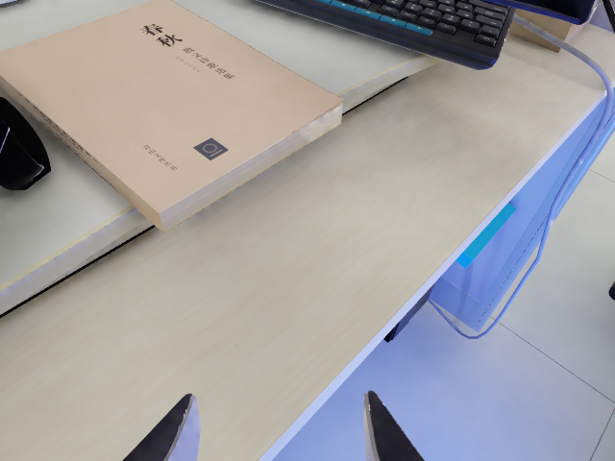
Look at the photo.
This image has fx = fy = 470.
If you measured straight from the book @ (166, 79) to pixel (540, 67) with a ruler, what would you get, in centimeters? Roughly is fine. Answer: approx. 44 centimeters
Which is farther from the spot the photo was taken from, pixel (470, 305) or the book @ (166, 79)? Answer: pixel (470, 305)
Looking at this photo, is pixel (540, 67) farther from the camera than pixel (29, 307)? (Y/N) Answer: Y
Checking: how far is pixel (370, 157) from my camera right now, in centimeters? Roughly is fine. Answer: approx. 43 centimeters
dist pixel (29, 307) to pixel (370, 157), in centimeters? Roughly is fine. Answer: approx. 29 centimeters
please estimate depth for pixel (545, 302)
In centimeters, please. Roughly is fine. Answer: approx. 125 centimeters
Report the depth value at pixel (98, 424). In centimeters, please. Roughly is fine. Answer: approx. 26 centimeters
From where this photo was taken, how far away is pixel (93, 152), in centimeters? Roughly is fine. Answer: approx. 29 centimeters
